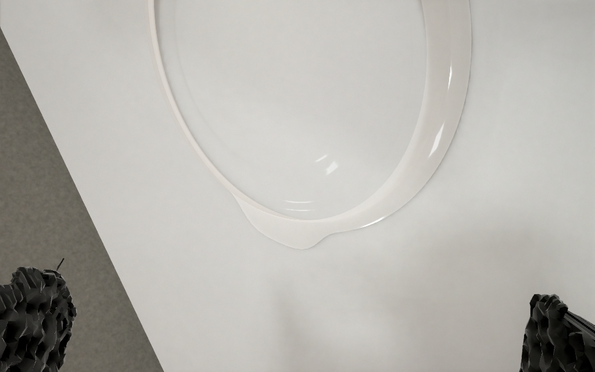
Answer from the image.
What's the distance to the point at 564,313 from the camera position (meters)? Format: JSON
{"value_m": 0.087}

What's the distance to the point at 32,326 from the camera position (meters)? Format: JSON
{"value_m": 0.087}

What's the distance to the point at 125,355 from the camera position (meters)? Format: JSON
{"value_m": 0.354}

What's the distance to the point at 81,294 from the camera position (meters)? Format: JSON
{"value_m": 0.341}

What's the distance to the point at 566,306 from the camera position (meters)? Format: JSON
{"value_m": 0.086}

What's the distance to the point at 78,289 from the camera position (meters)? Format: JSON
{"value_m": 0.340}

